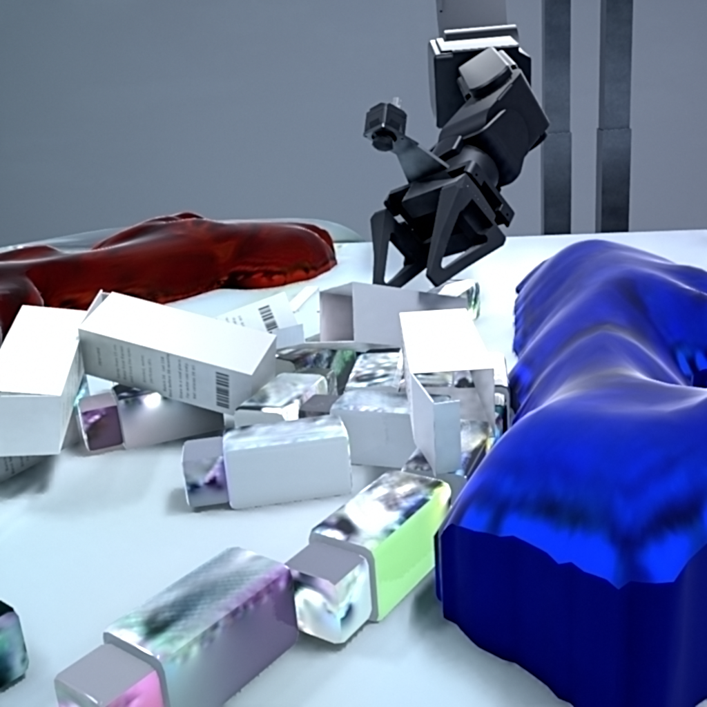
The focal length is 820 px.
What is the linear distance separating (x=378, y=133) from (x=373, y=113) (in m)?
0.018

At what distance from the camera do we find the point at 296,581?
350 mm

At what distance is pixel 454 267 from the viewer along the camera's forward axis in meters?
0.650

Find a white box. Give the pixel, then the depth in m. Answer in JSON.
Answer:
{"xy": [158, 342], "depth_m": 0.547}

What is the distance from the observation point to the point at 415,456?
438 millimetres

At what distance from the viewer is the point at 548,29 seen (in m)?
1.308

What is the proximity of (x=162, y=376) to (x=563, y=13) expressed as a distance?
3.386 ft

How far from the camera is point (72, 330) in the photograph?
1.859 feet

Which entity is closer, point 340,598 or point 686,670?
point 686,670

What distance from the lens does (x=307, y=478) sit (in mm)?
476

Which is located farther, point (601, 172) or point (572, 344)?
point (601, 172)

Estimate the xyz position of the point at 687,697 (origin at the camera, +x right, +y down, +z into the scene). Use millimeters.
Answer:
(121, 124, 298)

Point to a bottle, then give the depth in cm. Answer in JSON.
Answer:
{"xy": [152, 648], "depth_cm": 29.9}

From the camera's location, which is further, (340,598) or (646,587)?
(340,598)

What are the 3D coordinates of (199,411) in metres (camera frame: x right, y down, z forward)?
(-0.108, 0.041, 0.581)

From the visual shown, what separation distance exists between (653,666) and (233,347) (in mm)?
343

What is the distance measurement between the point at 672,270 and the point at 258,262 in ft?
1.649

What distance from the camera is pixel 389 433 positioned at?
50.5 cm

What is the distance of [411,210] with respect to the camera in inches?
27.52
